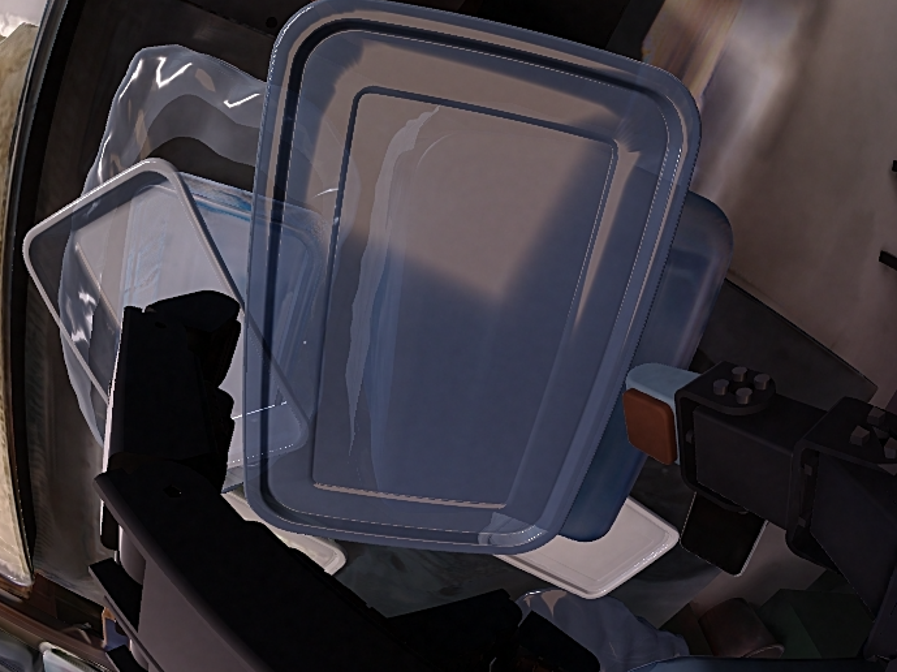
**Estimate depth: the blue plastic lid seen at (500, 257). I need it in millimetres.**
129 millimetres

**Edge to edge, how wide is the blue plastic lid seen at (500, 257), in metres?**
0.102 metres

